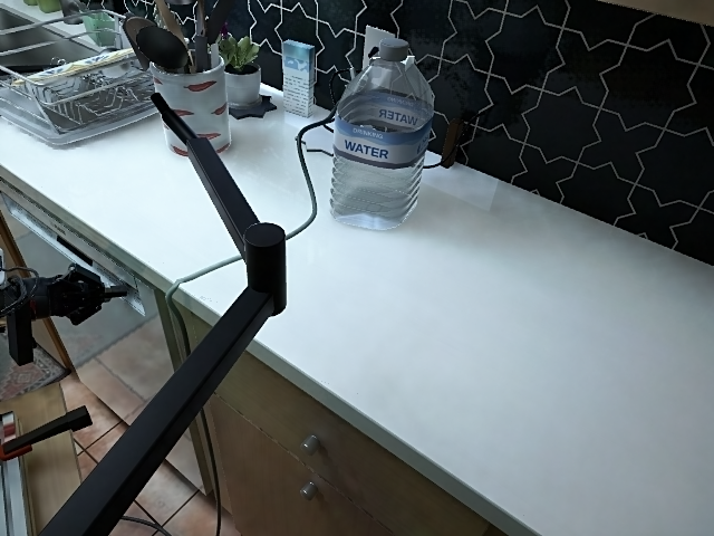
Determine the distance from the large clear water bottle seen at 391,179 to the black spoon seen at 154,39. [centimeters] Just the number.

44.8

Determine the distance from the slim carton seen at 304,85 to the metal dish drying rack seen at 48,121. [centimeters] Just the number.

53.9

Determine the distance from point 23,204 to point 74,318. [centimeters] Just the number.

29.7

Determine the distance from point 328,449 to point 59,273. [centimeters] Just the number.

78.4

